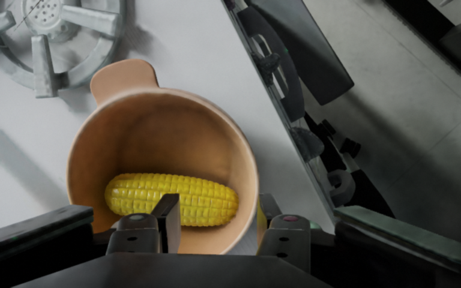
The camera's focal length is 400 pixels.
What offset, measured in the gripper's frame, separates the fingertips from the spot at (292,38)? 8.6 cm right, 12.6 cm up, 36.8 cm forward
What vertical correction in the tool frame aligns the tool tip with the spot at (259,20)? 12.7 cm up
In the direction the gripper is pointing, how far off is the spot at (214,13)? approximately 14.1 cm
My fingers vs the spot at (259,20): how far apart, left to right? 3.4 cm right
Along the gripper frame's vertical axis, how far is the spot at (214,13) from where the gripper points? 11.2 cm up
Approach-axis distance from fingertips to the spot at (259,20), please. approximately 24.8 cm
